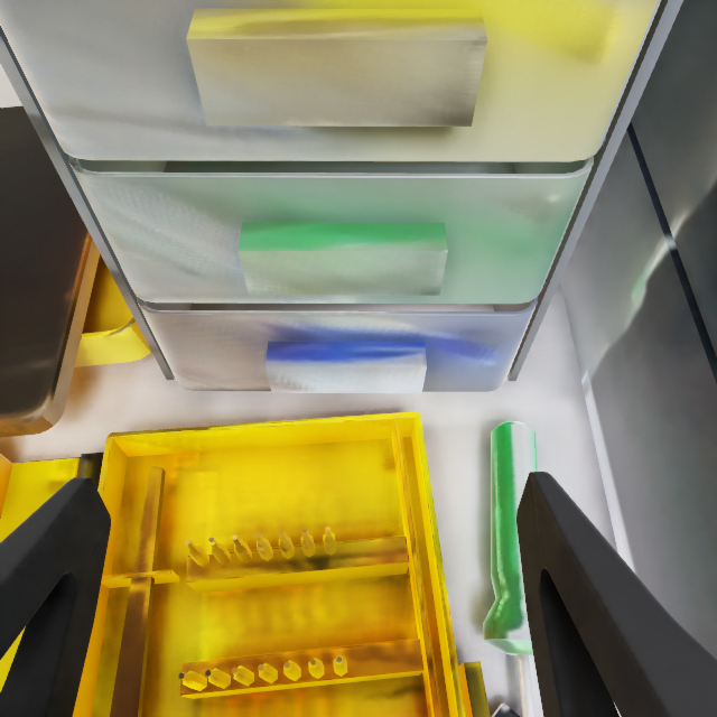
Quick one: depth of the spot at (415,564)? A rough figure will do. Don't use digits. Eighteen centimetres
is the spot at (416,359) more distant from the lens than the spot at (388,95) Yes
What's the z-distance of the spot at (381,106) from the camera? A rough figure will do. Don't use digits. Twelve centimetres
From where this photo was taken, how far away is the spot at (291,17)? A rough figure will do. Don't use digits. Eleven centimetres
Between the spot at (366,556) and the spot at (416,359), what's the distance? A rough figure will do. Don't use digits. Six centimetres
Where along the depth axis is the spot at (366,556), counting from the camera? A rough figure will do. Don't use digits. Nineteen centimetres
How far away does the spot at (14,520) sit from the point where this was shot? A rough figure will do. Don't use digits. Twenty centimetres
